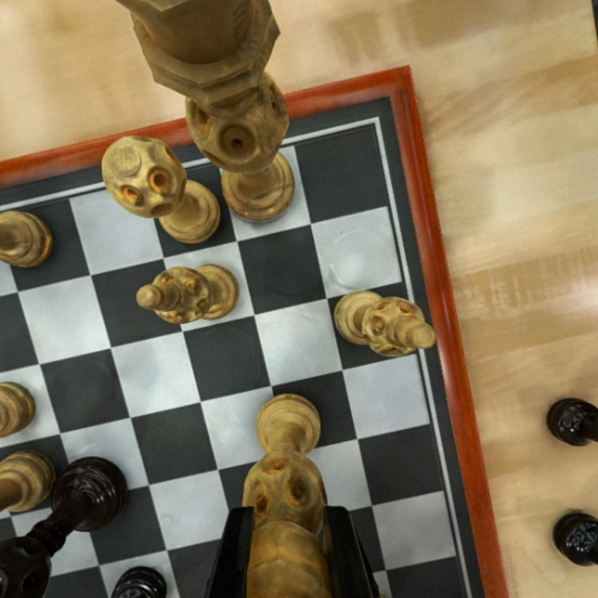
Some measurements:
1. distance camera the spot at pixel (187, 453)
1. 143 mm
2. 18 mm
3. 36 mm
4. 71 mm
1. 143 mm
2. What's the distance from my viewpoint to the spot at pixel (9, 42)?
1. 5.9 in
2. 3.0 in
1. 5.9 in
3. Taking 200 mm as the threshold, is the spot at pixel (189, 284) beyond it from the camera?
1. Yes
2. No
2. No
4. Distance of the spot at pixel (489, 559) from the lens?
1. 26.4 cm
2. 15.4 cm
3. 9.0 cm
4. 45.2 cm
2. 15.4 cm
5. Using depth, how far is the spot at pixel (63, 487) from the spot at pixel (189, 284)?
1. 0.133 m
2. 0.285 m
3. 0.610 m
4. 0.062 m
1. 0.133 m
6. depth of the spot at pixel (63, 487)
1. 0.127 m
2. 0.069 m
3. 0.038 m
1. 0.127 m
